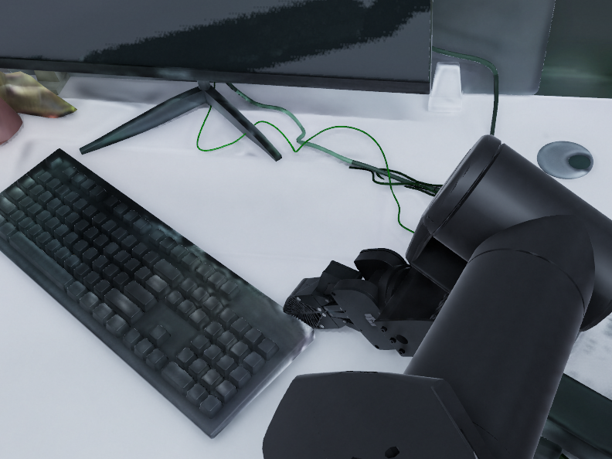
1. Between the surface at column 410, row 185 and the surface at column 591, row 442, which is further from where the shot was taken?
surface at column 410, row 185
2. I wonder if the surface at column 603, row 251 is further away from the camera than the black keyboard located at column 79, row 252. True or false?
False
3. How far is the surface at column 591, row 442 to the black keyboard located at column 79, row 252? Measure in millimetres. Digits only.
568
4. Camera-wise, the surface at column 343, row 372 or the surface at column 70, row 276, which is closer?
surface at column 343, row 372
